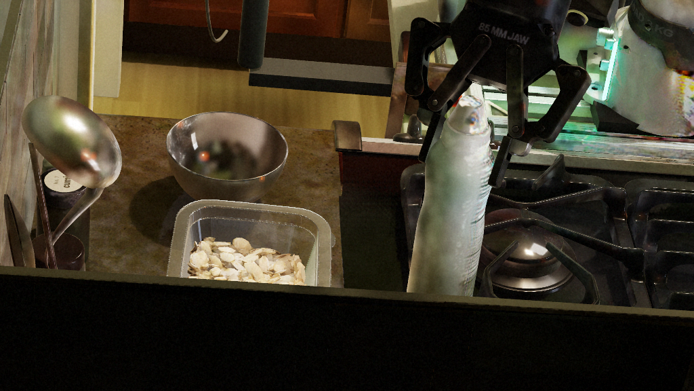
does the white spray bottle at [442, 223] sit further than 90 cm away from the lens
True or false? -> true
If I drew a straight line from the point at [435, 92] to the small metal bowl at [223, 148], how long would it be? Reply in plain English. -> Measured point to point, the point at [435, 92] and the small metal bowl at [223, 148] are 51 cm apart.
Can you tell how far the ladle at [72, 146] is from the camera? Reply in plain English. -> The camera sees the ladle at [72, 146] at a depth of 126 cm.
